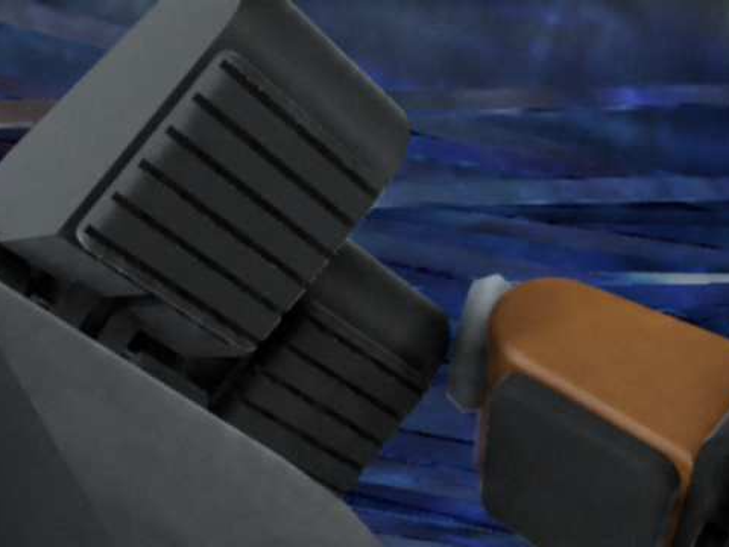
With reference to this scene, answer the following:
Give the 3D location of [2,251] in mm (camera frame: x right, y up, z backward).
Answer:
(-31, 2, -102)

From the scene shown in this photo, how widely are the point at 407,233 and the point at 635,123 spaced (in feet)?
0.137

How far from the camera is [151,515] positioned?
31mm

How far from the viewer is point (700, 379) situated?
0.390 ft

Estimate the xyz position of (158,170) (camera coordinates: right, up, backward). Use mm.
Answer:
(-17, 8, -95)

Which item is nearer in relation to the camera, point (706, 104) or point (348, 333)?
point (348, 333)

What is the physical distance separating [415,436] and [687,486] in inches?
2.74

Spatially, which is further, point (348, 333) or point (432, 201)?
point (432, 201)

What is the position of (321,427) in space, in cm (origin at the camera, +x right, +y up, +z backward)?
(-0.5, -1.6, -12.5)

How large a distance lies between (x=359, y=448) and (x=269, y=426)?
0.012 meters

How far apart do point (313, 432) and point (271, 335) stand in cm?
1.3

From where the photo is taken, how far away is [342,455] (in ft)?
0.425

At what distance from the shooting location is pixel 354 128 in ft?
0.344

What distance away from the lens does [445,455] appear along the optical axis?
179 mm

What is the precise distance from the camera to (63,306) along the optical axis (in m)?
0.104

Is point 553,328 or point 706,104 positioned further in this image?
point 706,104

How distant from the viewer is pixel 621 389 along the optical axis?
118 millimetres

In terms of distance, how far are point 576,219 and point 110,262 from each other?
0.107 m

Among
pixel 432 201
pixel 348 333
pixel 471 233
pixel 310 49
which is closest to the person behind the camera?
pixel 310 49

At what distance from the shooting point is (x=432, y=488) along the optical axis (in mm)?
186

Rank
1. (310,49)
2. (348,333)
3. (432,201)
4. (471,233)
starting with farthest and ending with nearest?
(471,233) > (432,201) > (348,333) > (310,49)

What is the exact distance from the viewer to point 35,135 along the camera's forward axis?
10.7cm

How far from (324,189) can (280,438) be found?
0.106ft
